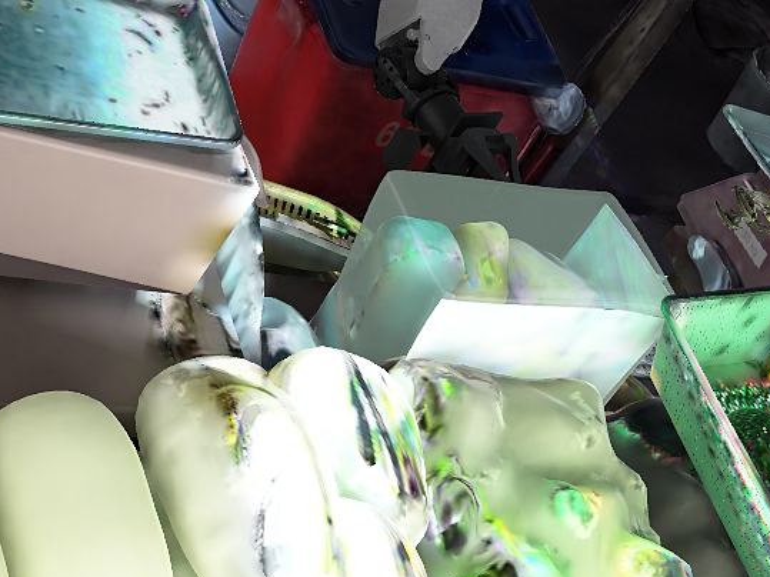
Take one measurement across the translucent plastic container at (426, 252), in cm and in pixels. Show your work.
True span ≈ 27.6 cm
Edge pixels: (350, 252), (659, 309)
Span in pixels = √((659 − 350)² + (309 − 252)²) = 314 px
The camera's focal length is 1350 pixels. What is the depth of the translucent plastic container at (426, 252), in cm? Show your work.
Distance from the camera = focal length × true span / span in pixels = 1350 × 27.6 / 314 = 118.7 cm
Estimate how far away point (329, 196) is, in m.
2.858
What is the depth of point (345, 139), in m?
2.740
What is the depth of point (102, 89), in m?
1.004
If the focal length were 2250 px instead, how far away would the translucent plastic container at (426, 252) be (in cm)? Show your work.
Distance from the camera = focal length × true span / span in pixels = 2250 × 27.6 / 314 = 197.8 cm
